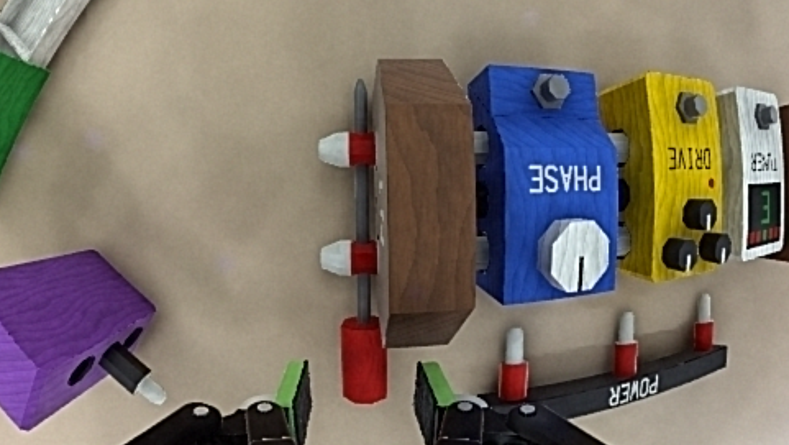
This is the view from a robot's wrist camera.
the power bar at 696,358 distance from viewpoint: 16.3 centimetres
the spot at 337,68 ahead of fingertips along the approach axis: 4.2 centimetres
the power bar at 696,358 left or right of hand: right
Own-frame vertical end effector shift toward the power bar at 696,358: down
lateral gap from the jaws to the spot at 337,68: left: 1.3 centimetres
